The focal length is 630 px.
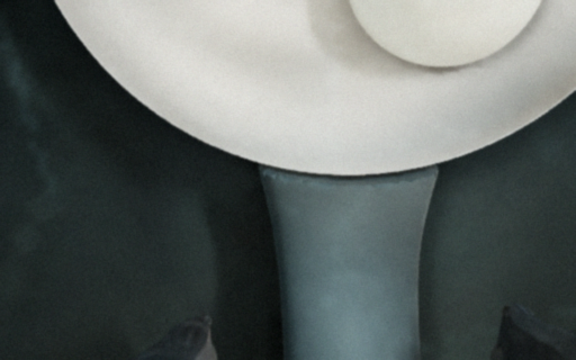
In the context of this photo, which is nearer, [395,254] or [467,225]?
[395,254]

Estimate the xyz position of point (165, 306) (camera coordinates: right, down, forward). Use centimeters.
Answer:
(-2.7, 2.8, 13.9)

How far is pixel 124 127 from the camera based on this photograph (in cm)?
13.5

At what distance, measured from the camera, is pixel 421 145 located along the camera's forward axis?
12.0 centimetres

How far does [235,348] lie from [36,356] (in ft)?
0.147

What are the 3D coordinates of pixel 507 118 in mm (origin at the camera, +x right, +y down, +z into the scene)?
(41, -11, 117)

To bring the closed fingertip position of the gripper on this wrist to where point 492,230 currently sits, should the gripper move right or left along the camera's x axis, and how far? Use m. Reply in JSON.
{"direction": "right", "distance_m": 0.034}

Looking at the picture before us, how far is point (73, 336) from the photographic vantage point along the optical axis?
14.0cm

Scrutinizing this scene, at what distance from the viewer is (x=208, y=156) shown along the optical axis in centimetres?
13.6

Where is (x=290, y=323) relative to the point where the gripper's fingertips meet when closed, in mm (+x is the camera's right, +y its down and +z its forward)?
(-10, 0, 6)

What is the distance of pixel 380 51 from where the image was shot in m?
0.130

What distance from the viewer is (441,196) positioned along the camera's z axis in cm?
13.7

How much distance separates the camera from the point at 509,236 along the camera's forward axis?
0.138 meters

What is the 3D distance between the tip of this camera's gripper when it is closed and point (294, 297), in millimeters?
13

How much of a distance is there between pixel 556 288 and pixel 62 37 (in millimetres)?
121

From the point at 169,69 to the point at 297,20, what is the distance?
1.12 inches

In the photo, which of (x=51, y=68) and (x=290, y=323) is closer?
(x=290, y=323)

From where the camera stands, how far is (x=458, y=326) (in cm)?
14.0

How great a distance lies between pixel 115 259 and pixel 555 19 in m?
0.104

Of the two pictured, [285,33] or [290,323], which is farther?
[285,33]

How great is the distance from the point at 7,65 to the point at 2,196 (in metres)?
0.028

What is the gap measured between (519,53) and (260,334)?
81 millimetres

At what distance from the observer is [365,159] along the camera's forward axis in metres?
0.119

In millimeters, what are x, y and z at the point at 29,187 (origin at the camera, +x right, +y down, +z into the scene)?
(-56, 2, 136)
